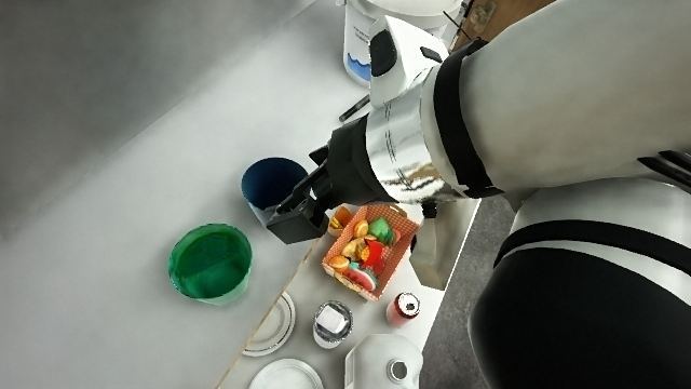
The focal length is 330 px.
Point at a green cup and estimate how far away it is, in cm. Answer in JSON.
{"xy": [205, 256], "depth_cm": 38.2}
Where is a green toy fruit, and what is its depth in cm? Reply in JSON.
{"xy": [377, 231], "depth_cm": 96.2}
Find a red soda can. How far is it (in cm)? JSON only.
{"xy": [402, 303], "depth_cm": 81.0}
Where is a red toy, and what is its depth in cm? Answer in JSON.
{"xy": [371, 258], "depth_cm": 91.8}
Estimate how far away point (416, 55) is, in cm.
21.4
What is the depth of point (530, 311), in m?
0.13
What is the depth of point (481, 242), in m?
2.07
